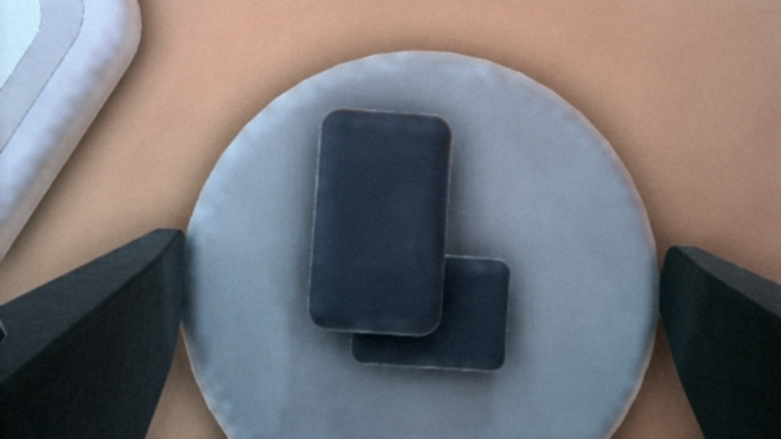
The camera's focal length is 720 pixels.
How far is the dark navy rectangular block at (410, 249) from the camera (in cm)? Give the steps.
True span ~ 3.5 cm
Edge pixels: (404, 366), (419, 113)
Span in pixels = sqrt((419 - 404)**2 + (366 - 113)**2) = 253 px
Depth = focal length * true span / span in pixels = 720 * 3.5 / 253 = 10.0 cm
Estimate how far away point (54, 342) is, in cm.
7.1
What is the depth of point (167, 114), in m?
0.118
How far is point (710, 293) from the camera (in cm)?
9.8
